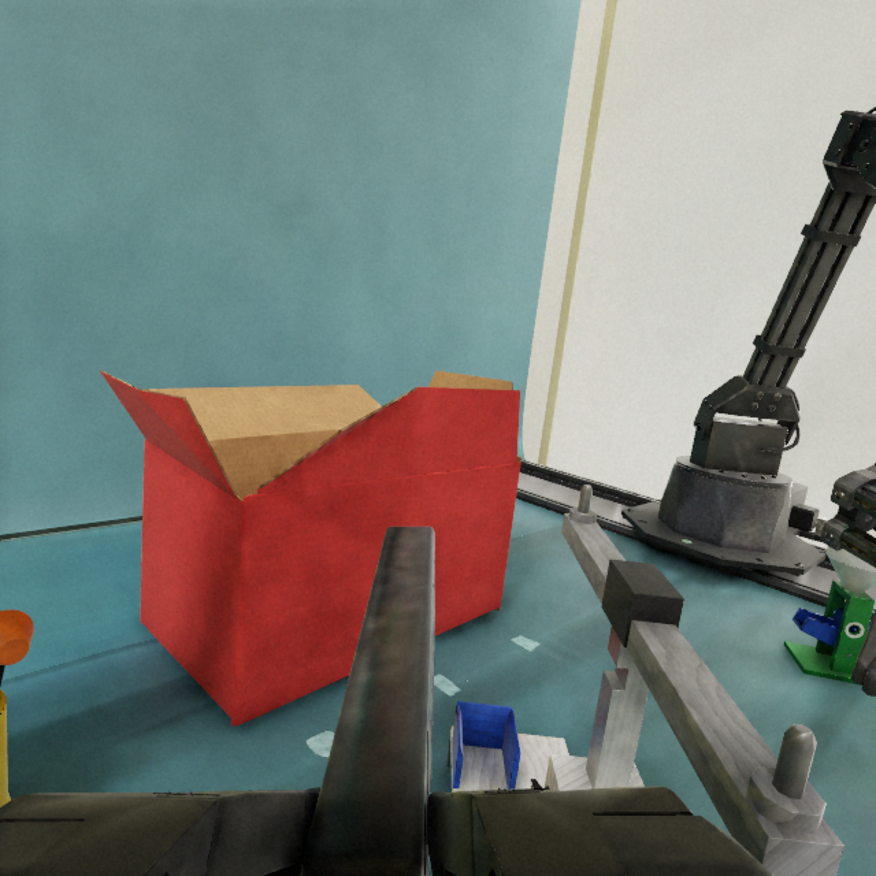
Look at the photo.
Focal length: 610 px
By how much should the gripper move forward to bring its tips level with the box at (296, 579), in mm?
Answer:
210
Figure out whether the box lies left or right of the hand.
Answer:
left
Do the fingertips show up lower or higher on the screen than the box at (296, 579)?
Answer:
lower
